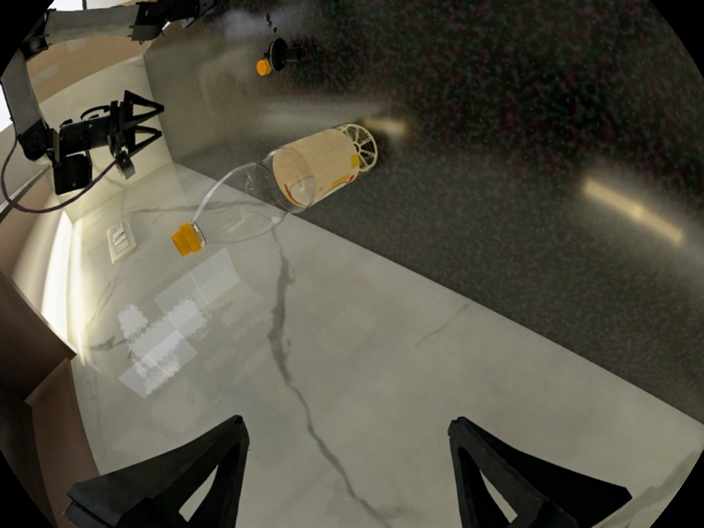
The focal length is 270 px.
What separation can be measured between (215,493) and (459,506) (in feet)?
0.322

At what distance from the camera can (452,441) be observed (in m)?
0.096

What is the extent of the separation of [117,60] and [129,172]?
1285 millimetres

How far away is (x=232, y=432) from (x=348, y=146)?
30.9 cm

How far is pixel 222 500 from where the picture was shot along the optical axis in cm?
7.0

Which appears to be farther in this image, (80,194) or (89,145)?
(89,145)

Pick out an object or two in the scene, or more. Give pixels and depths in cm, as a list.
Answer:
- black lid (278, 54): 30.7 cm
- wall switch plate (124, 243): 57.9 cm
- clear plastic bottle (237, 199): 23.2 cm

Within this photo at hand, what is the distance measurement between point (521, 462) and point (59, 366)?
68.5 cm

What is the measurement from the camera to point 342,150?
1.002 ft

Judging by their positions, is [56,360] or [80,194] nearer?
[80,194]

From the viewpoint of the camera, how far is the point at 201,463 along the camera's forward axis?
0.198 ft

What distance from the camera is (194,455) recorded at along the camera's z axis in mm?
61

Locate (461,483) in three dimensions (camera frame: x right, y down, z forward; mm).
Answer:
(44, 87, 78)

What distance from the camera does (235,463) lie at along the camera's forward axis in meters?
0.084

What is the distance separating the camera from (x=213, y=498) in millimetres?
70

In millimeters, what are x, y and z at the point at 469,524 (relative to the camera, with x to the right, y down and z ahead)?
(44, 98, 63)

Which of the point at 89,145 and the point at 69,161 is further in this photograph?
the point at 89,145

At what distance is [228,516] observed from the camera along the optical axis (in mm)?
65
